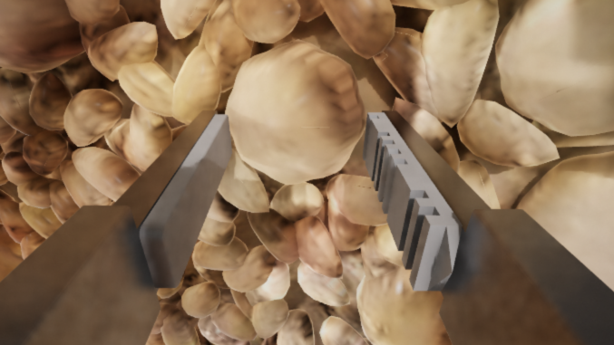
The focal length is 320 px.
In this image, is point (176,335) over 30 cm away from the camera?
Nope
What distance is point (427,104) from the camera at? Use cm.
8.1
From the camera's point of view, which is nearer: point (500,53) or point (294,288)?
point (500,53)
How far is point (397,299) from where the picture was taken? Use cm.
9.7
